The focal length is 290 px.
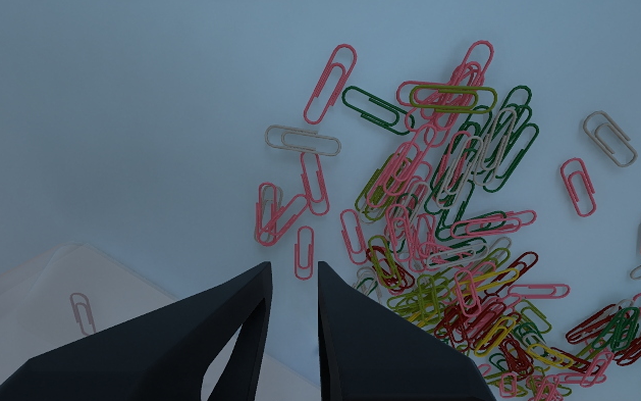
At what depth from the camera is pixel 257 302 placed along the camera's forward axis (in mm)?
88

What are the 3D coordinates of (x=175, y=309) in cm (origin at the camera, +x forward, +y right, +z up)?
(5.8, -2.9, -2.2)

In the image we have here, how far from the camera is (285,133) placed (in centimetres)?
10.5

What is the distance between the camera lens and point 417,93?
0.326 feet

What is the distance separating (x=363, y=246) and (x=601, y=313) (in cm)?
12.3

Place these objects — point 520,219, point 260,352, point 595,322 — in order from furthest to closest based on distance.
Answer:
point 595,322 → point 520,219 → point 260,352

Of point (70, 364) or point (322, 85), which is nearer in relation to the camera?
point (70, 364)

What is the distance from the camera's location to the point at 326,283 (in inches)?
3.07

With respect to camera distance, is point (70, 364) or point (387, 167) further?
point (387, 167)

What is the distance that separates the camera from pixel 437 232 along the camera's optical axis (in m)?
0.12

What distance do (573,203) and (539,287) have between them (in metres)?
0.04

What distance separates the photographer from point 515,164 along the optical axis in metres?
0.11

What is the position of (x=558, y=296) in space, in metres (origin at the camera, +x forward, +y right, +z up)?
(0.135, 0.112, -0.045)

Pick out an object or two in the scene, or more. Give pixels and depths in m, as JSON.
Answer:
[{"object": "white paper clip", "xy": [298, 133], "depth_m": 0.105}, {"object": "pink paper clip", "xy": [310, 257], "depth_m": 0.128}, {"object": "olive paper clip", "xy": [465, 89], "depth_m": 0.092}, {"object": "yellow paper clip", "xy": [480, 288], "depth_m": 0.126}, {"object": "green paper clip", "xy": [513, 165], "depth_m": 0.109}]

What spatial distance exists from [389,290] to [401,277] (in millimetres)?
11

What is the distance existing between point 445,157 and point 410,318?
0.256 feet

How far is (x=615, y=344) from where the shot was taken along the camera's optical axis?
0.15m

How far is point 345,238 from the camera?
0.405 feet
